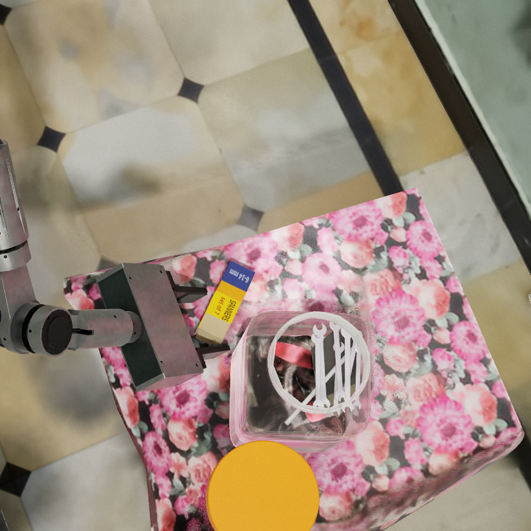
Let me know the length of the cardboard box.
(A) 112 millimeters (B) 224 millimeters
(A)
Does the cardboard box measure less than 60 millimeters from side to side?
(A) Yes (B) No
(A)
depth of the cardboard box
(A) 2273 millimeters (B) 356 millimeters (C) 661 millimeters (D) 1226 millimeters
(D)
